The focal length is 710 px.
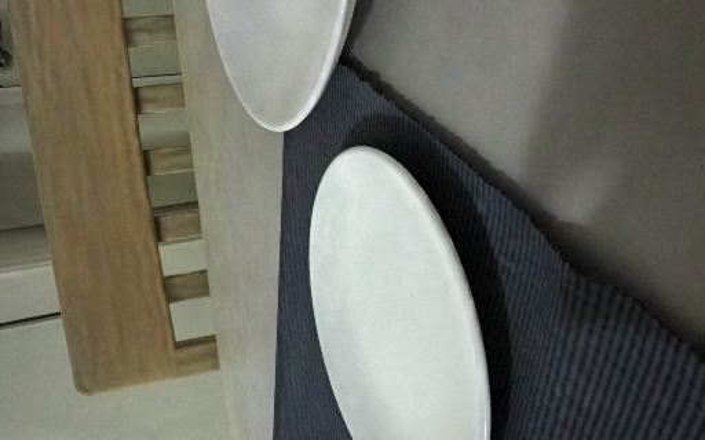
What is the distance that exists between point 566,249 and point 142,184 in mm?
551

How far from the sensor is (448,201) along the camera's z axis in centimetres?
22.8

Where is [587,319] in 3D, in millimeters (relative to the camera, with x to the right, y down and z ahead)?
(58, 25, 173)

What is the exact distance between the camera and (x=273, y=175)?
40.5cm

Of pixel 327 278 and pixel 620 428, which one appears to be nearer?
pixel 620 428

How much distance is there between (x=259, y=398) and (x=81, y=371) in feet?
0.76

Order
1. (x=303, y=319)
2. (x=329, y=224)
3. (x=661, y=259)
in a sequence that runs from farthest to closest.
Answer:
(x=303, y=319), (x=329, y=224), (x=661, y=259)

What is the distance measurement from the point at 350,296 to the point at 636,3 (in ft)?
0.60

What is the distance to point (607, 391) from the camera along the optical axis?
17.3 centimetres

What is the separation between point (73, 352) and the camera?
2.171 ft

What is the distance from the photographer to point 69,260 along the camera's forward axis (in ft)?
2.17

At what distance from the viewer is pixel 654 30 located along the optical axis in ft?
0.48

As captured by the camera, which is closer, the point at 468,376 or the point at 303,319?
the point at 468,376

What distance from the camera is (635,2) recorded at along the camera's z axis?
15.1 cm

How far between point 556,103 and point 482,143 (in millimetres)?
35

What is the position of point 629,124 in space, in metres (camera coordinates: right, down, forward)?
(0.062, -0.021, 0.157)

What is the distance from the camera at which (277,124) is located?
303 millimetres
